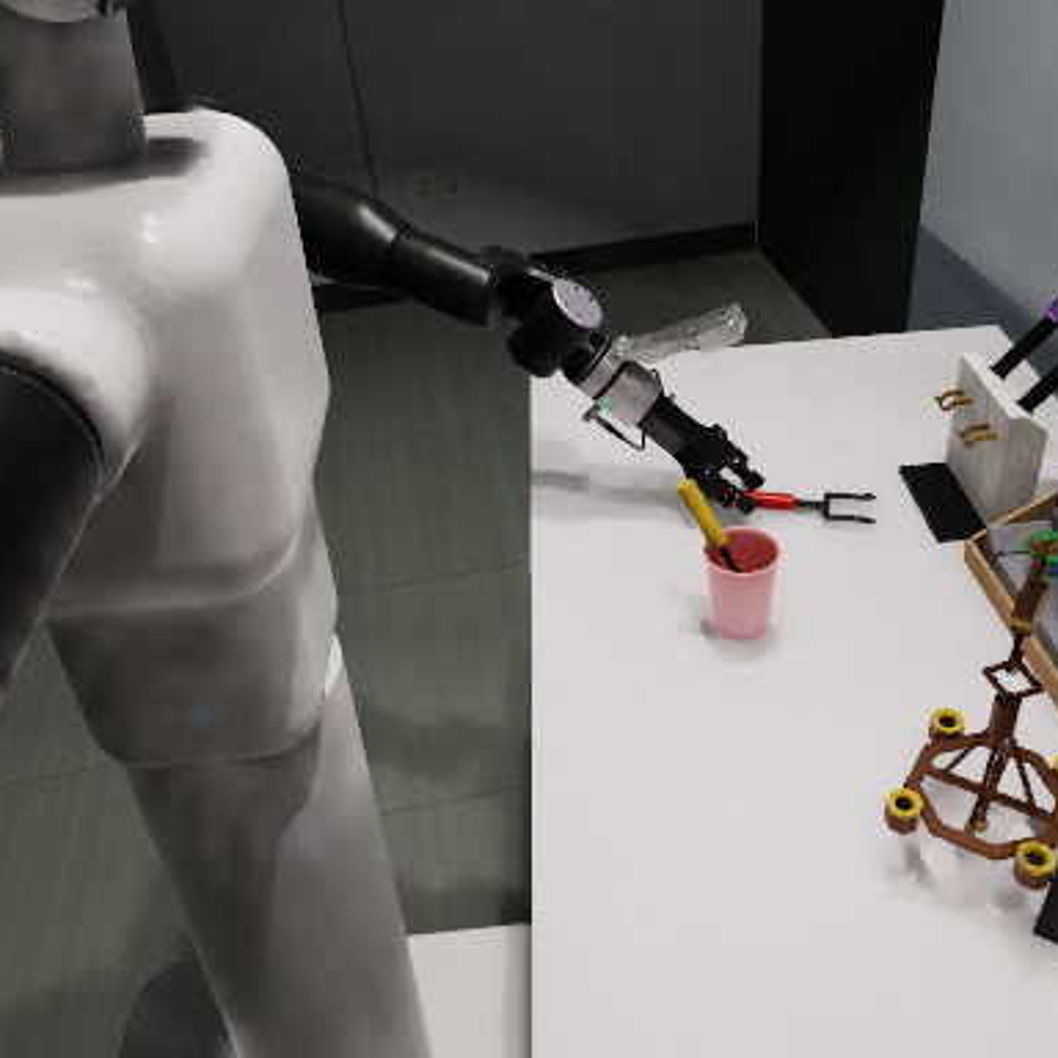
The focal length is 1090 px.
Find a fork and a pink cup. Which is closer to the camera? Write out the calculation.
Fork: pixel (764, 502), depth ≈ 112.5 cm
Pink cup: pixel (753, 593), depth ≈ 94.2 cm
Comparison: 94.2 < 112.5
Closer: pink cup
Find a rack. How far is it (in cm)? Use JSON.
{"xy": [993, 483], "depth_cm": 104.4}
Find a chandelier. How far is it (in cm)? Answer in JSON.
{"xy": [1034, 863], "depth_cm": 72.0}
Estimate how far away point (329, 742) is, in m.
0.787
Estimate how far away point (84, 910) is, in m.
1.682
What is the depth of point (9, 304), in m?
0.469
